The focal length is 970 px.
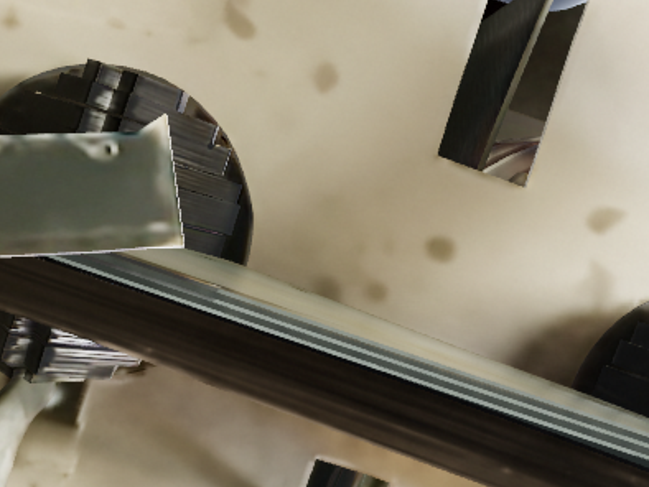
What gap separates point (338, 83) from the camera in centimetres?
28.8

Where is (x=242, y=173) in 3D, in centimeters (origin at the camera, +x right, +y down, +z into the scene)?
(-2.4, -2.1, 28.8)

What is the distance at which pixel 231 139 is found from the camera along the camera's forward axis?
288 millimetres

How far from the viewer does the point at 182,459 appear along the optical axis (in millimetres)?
296

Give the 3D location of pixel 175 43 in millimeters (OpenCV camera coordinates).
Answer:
(-44, -59, 285)

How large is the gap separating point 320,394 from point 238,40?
118 mm

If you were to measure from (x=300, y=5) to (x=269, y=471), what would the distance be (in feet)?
0.462

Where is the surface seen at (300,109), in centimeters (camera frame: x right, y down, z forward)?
(-0.7, -4.0, 28.8)

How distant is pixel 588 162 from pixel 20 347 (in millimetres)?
171

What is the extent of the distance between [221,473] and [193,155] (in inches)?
3.92

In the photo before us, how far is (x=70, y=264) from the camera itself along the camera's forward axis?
8.22 inches

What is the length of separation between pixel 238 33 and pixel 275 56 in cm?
1.3

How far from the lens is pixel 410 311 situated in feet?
0.964

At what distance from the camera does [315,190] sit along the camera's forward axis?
0.290 metres

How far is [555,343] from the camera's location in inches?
11.67

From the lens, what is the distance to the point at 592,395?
0.297 metres

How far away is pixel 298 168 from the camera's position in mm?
289
